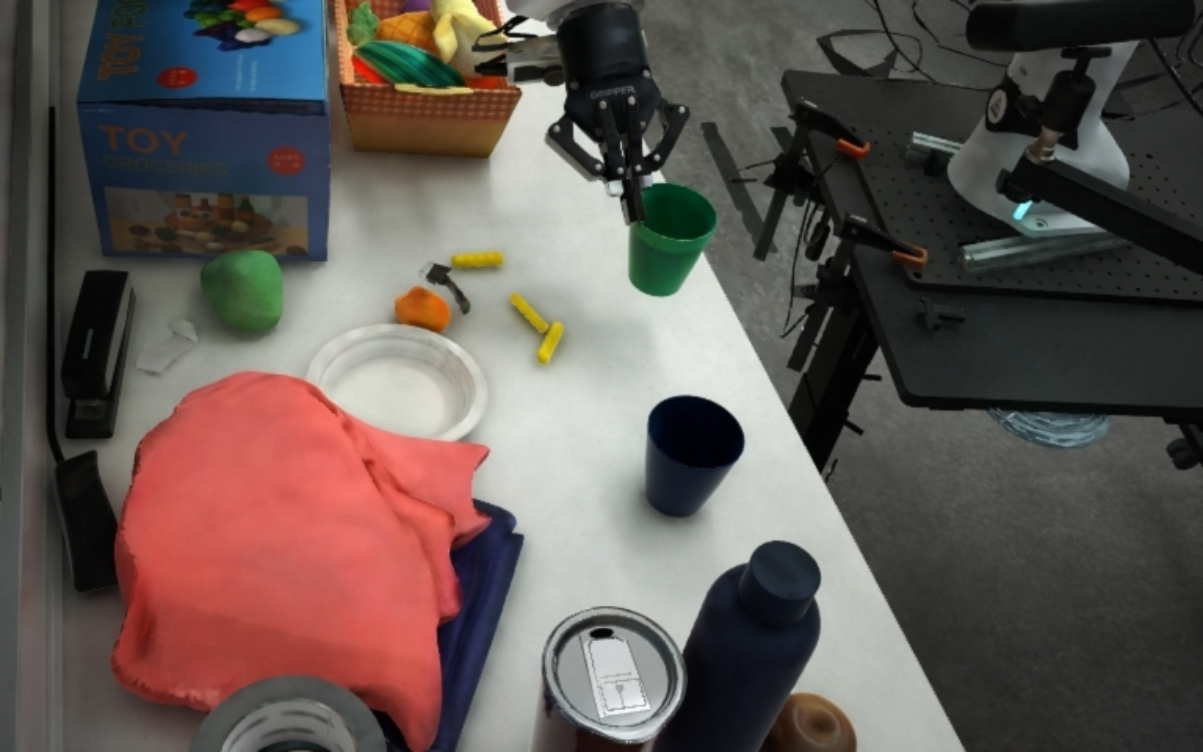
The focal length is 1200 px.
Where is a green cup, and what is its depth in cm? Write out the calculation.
Pixel: (661, 254)
Edges: (639, 290), (690, 188)
Size in pixels = √((690 - 639)² + (290 - 188)²) = 114 px
True size ≈ 10.3 cm
Depth = focal length × true size / size in pixels = 1200 × 10.3 / 114 = 108.4 cm
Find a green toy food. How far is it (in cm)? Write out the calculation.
Pixel: (245, 276)
Edges: (242, 249), (242, 331)
Size in pixels = 331 - 249 = 82 px
True size ≈ 7.2 cm
Depth = focal length × true size / size in pixels = 1200 × 7.2 / 82 = 105.4 cm
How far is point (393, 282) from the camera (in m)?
1.132
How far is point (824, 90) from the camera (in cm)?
161.6
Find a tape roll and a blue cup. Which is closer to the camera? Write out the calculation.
Tape roll: at (262, 712), depth ≈ 71.1 cm
Blue cup: at (693, 428), depth ≈ 100.2 cm
Depths: 71.1 < 100.2
Closer to the camera: tape roll
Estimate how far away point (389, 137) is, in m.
1.246
